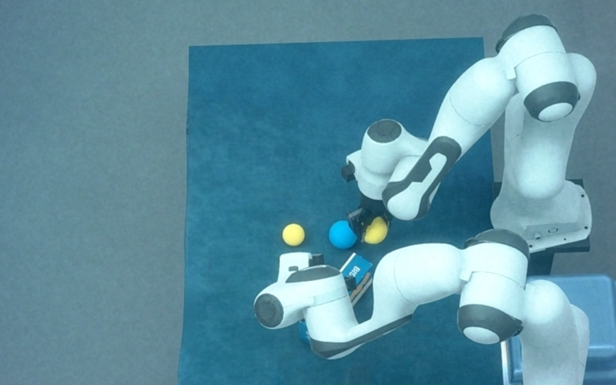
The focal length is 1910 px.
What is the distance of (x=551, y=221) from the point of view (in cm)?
417.6

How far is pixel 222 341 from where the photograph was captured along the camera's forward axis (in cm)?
416.7

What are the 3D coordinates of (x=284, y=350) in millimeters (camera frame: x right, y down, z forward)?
(-50, 343, 4154)

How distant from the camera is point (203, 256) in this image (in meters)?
4.264

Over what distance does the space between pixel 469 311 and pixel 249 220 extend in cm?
97.3

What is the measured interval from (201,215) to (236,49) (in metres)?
0.448

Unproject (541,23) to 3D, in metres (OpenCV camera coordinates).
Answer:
(0.447, -0.325, 3.671)

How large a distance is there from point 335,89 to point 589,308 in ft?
2.618

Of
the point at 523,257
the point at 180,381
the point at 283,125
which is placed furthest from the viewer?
the point at 283,125

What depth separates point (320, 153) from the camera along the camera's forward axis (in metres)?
4.380

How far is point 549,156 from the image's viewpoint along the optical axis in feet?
12.718

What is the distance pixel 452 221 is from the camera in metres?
4.292

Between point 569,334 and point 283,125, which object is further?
point 283,125

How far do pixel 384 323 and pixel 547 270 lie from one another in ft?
2.853

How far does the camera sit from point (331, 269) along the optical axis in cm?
372.5

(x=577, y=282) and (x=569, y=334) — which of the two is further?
(x=577, y=282)

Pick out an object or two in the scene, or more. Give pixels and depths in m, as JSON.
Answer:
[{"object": "yellow ball", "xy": [295, 233], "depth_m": 4.234}]

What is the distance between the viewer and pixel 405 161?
391.5 cm
